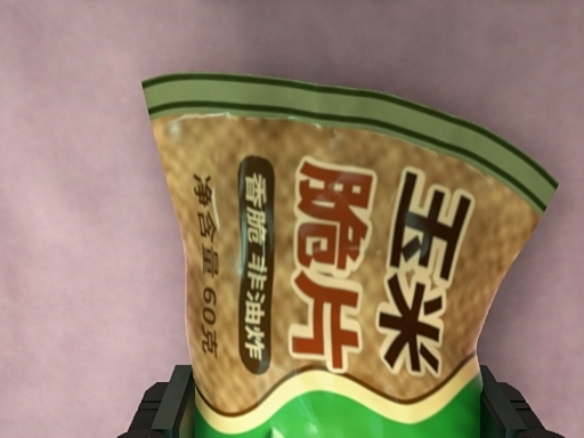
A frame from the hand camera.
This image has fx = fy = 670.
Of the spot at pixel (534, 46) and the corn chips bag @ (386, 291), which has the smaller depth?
The corn chips bag @ (386, 291)
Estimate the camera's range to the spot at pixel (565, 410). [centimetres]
About 22 cm
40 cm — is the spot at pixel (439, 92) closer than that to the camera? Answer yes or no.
Yes
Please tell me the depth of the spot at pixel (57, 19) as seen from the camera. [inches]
About 8 in
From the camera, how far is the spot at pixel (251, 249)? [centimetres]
About 16 cm
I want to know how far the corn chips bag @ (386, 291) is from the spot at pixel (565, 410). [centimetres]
About 10 cm
